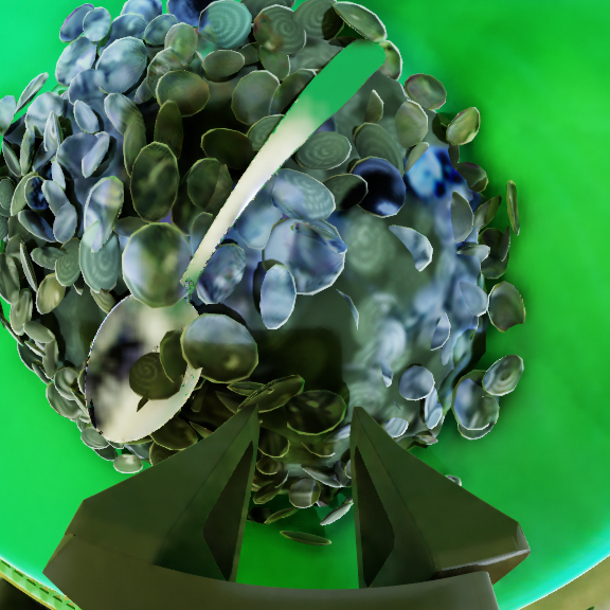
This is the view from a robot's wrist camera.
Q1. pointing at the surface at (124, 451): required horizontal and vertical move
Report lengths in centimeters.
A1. Left by 11.2 cm, down by 6.1 cm.

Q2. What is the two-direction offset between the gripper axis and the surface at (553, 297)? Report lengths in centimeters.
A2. Right by 9.8 cm, up by 4.6 cm.

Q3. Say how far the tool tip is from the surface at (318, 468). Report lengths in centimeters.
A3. 4.4 cm.

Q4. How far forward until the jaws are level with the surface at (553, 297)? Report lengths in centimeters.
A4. 0.8 cm.

